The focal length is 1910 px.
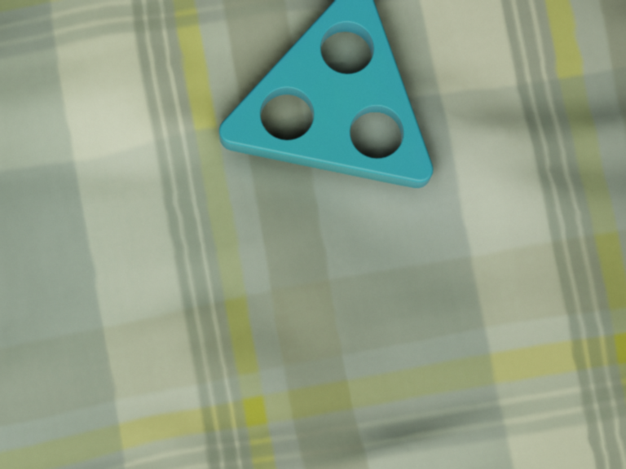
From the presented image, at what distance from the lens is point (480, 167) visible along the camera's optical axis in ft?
1.514

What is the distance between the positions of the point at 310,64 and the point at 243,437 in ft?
0.297

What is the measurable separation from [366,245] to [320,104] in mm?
36

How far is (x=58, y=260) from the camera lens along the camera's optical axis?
0.457 metres

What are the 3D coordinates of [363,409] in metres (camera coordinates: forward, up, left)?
(0.454, -0.042, -0.012)

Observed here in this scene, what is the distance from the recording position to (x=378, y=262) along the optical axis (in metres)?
0.461

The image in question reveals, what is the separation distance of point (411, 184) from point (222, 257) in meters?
0.049

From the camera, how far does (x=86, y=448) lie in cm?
45.0

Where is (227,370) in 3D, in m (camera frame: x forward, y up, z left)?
(0.453, -0.032, 0.020)

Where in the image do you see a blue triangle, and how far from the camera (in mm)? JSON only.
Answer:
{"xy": [301, 75], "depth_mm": 459}

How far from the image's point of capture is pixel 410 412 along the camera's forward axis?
17.90 inches

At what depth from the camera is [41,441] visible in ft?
1.476

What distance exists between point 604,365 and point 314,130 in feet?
0.294

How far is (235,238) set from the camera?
459mm

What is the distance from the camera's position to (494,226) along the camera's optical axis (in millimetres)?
461
